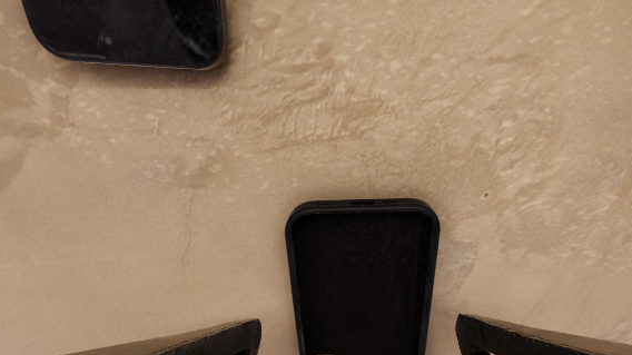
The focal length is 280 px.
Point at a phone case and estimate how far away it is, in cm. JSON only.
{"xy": [381, 337], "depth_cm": 17.3}
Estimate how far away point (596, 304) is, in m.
0.166
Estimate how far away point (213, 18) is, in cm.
10.3
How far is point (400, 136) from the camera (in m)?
0.129
